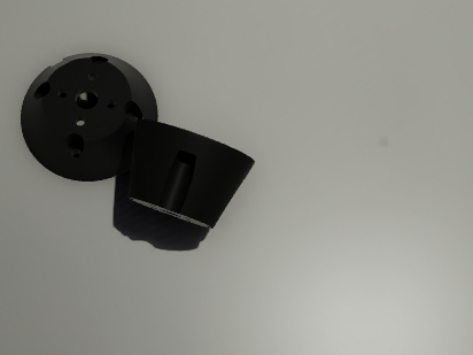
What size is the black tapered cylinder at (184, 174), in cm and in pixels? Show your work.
Physical size ≈ 5.4 cm
Opposite edges: (132, 155), (235, 193)
Apparent size = √((235 − 132)² + (193 − 155)²) = 110 px
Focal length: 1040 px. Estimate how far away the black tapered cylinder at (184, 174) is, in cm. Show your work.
Depth = focal length × physical size ÷ apparent size = 1040 × 5.4 ÷ 110 = 51.1 cm
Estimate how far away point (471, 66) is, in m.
0.576
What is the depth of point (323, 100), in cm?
56.8
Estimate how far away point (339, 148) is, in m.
0.556
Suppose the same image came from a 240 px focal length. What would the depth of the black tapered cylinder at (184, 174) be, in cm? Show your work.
Depth = focal length × physical size ÷ apparent size = 240 × 5.4 ÷ 110 = 11.8 cm
